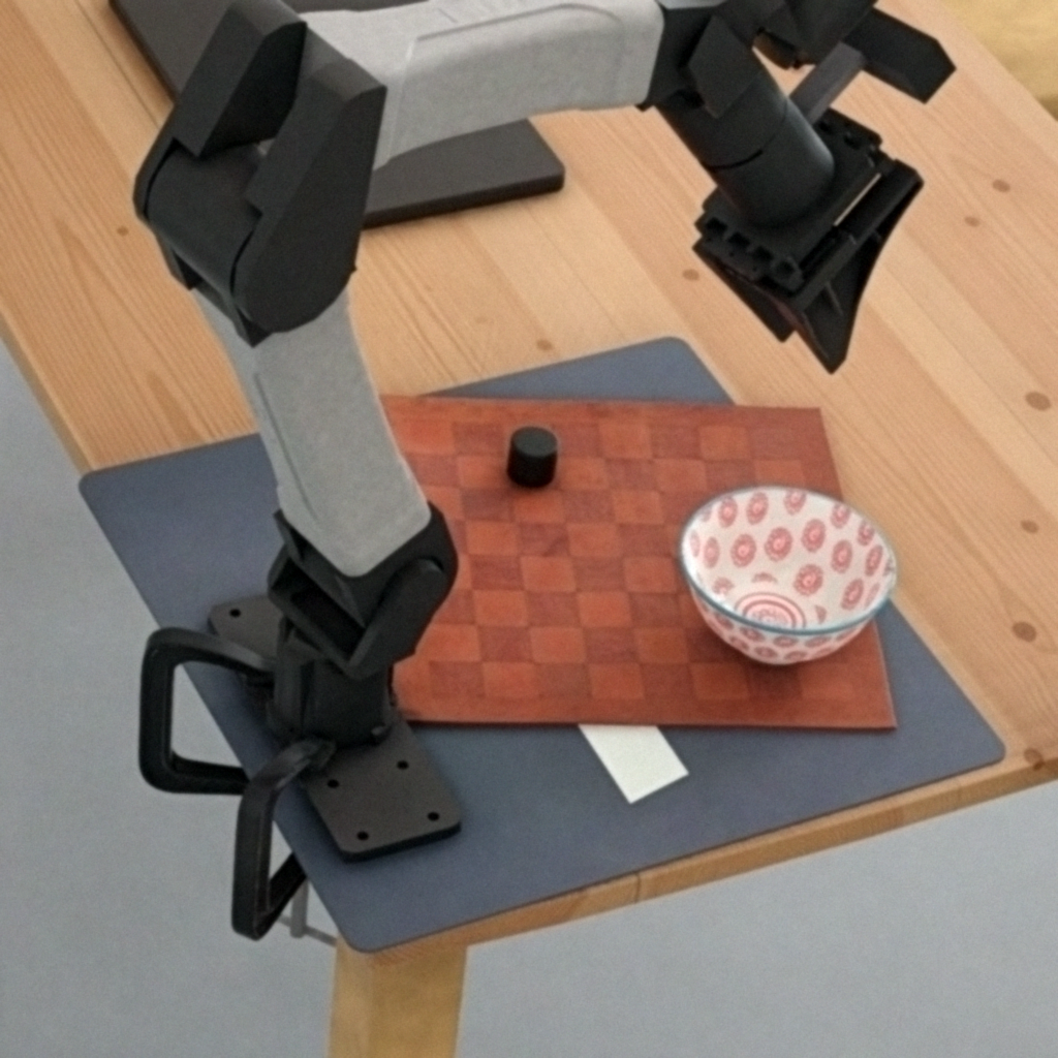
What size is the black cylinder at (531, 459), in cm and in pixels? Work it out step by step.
True size ≈ 3.6 cm
Endpoints: (528, 486), (537, 426)
Size in pixels = √((537 − 528)² + (486 − 426)²) = 61 px
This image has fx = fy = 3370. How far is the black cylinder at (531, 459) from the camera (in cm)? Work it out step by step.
Distance = focal length × true size ÷ size in pixels = 3370 × 3.6 ÷ 61 = 198.9 cm
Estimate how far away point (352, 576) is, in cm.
170.0
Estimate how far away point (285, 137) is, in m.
1.49
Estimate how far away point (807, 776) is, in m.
1.82
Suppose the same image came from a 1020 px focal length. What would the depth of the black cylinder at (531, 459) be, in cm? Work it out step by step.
Distance = focal length × true size ÷ size in pixels = 1020 × 3.6 ÷ 61 = 60.2 cm
